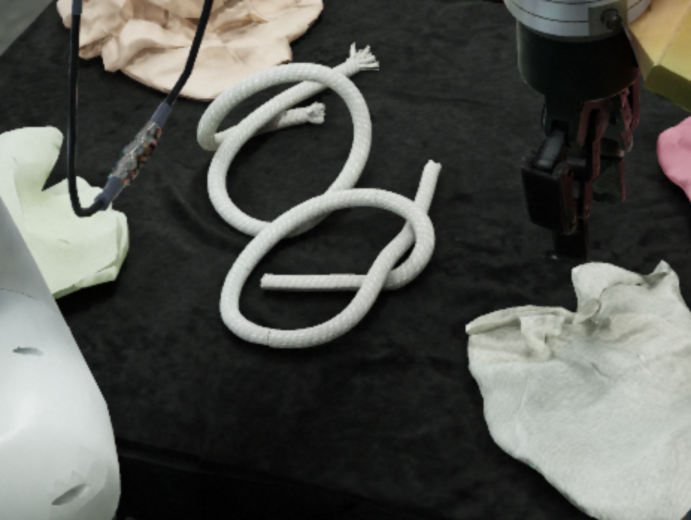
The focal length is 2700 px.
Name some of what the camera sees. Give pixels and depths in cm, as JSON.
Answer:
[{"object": "white rope", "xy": [414, 224], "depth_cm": 189.5}]

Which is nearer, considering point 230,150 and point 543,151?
point 543,151

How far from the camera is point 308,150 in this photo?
2032mm

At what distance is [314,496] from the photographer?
1.727 metres

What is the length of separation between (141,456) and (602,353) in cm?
31.0

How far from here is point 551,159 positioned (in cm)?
158.9

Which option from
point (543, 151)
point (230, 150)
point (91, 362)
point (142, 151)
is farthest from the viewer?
point (230, 150)

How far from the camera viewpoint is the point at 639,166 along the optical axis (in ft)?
6.447

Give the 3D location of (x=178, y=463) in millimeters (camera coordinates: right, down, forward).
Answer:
(-109, 133, 1766)

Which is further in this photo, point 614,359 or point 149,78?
point 149,78

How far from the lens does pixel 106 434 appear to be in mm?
1309

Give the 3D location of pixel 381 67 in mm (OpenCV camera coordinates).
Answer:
(28, -150, 2108)

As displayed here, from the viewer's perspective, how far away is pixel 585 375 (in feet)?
5.676

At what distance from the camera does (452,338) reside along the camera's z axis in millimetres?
1831

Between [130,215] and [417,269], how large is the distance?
240 mm

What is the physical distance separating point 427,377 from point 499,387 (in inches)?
2.64

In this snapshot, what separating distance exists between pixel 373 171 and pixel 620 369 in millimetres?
351

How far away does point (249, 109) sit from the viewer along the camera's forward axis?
208.1 centimetres
